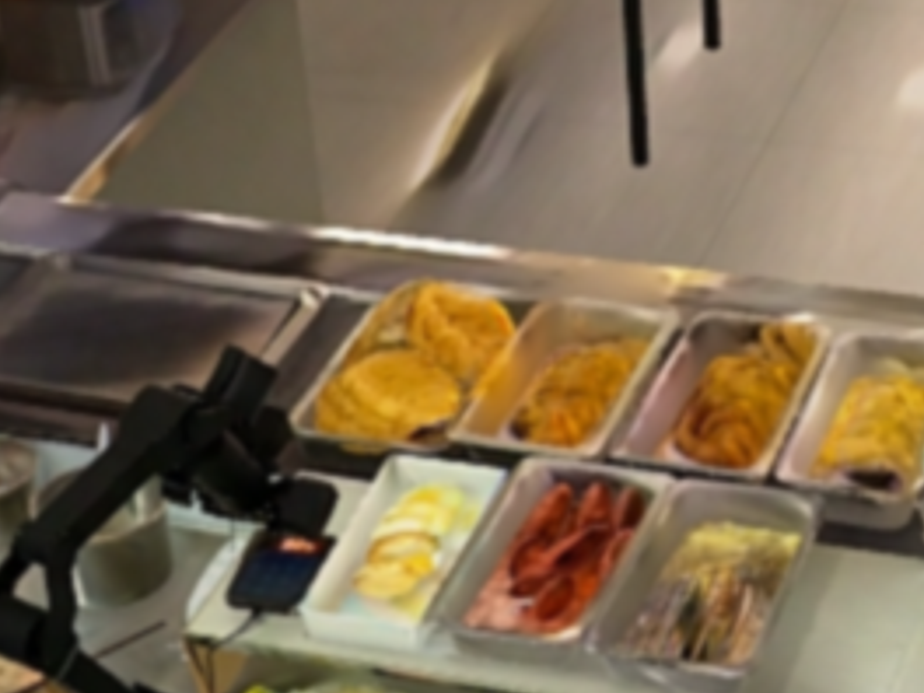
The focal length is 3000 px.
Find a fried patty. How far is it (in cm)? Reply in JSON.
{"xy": [369, 393], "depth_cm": 340.6}
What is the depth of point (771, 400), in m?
3.44
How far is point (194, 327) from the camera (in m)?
3.67
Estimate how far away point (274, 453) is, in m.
2.99
